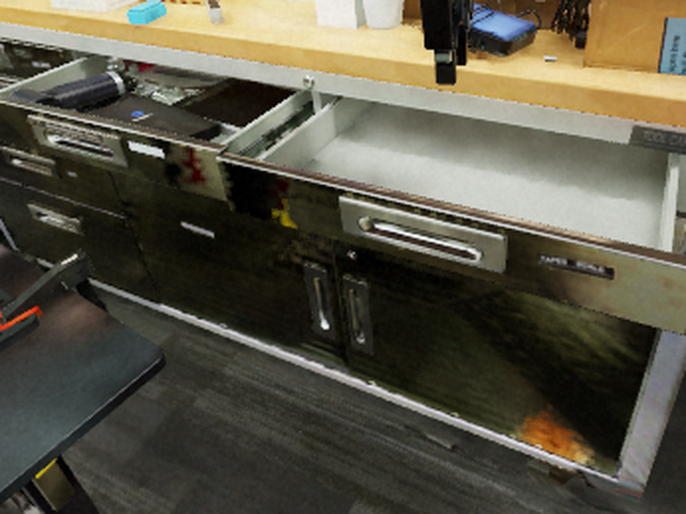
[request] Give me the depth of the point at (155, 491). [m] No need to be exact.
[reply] 1.4 m
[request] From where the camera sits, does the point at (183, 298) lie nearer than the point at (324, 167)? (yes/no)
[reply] no
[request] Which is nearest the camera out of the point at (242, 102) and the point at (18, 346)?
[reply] the point at (18, 346)
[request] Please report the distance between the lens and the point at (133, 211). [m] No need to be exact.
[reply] 1.4 m
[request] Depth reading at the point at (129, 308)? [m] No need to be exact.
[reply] 1.9 m
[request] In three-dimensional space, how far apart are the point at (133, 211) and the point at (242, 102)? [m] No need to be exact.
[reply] 0.5 m
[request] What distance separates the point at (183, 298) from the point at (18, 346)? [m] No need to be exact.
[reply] 0.8 m
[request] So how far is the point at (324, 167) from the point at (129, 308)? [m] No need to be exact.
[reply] 1.2 m
